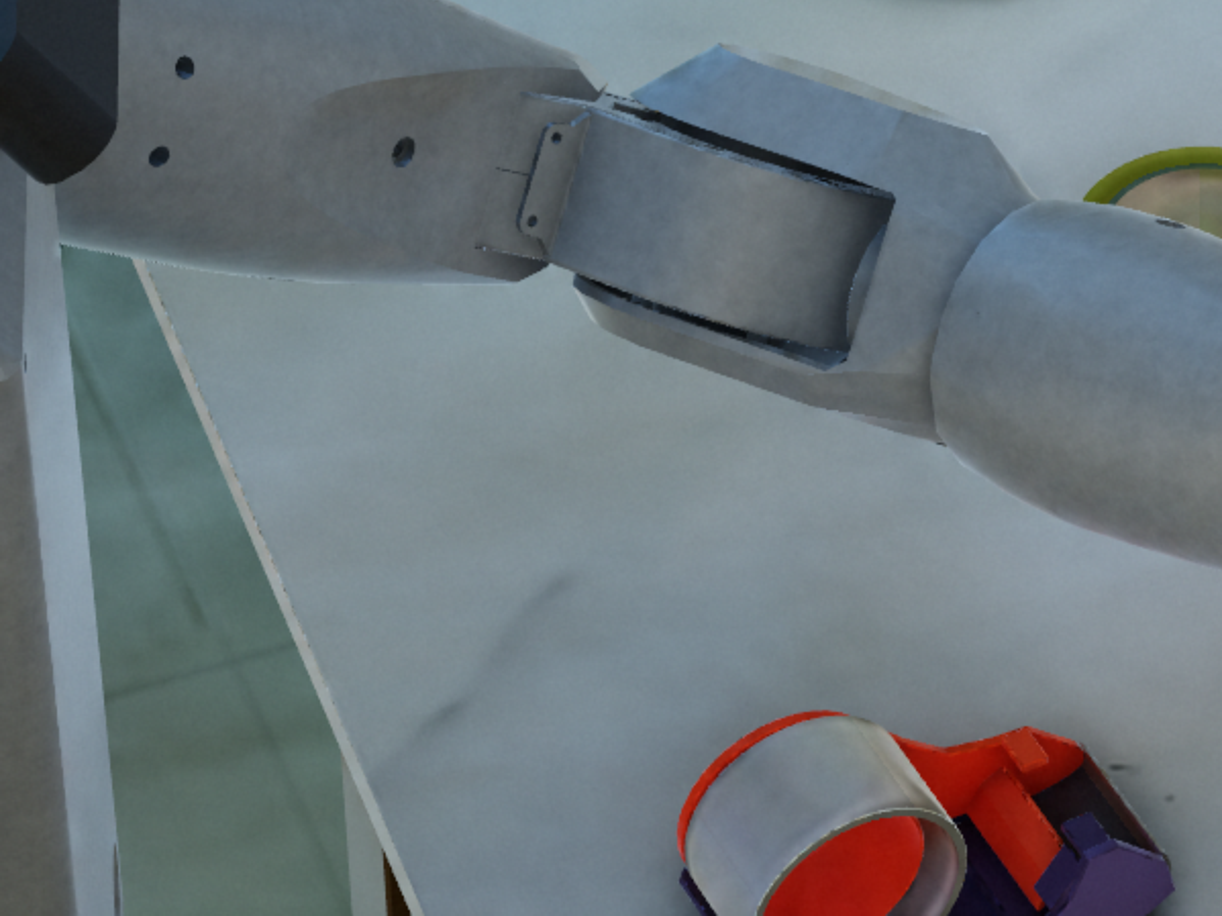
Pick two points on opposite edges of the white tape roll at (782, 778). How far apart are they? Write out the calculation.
Actual size ≈ 8.9 cm
Edges: (693, 816), (948, 816)
Size in the image = 948 - 693 = 255 px
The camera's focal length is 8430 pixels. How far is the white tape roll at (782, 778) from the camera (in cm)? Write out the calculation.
Depth = focal length · actual size / size in the image = 8430 · 8.9 / 255 = 294.2 cm
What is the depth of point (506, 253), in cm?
285.5
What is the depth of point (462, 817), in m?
3.012
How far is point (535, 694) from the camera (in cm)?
305.8
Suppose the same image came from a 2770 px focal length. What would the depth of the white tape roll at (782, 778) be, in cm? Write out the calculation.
Depth = focal length · actual size / size in the image = 2770 · 8.9 / 255 = 96.7 cm
